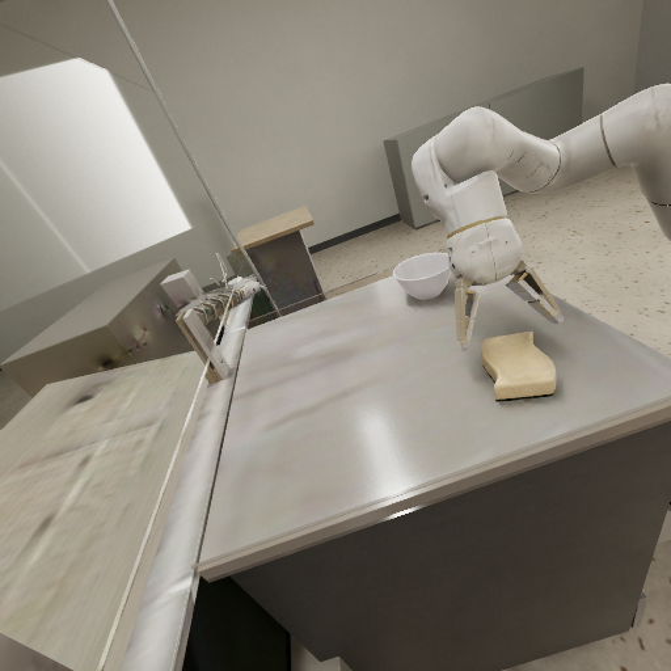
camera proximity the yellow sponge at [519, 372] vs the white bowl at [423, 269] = yellow sponge
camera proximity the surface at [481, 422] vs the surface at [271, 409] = surface at [481, 422]
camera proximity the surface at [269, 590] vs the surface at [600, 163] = surface at [269, 590]
